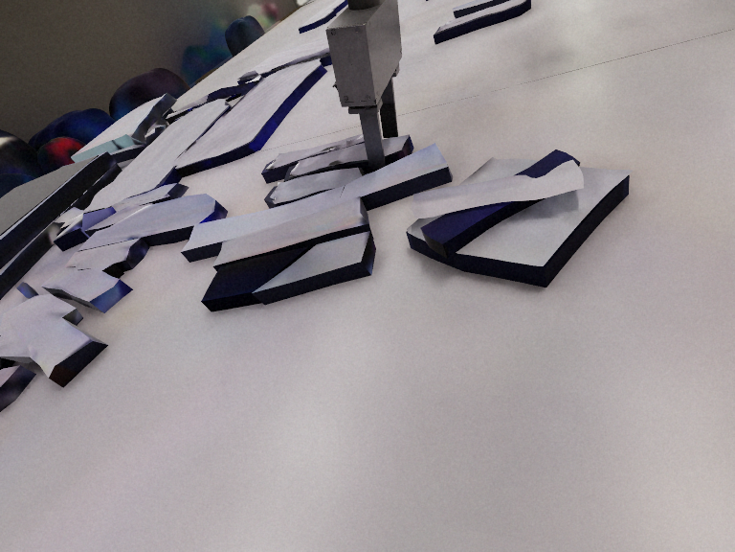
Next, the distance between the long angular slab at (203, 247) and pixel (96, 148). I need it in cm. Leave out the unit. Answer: 105
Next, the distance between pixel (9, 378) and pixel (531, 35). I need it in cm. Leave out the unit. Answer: 100
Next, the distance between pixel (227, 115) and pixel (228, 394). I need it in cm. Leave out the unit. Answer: 96
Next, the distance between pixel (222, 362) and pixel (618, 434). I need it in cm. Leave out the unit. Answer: 35
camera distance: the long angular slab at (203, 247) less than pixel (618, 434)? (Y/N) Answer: N
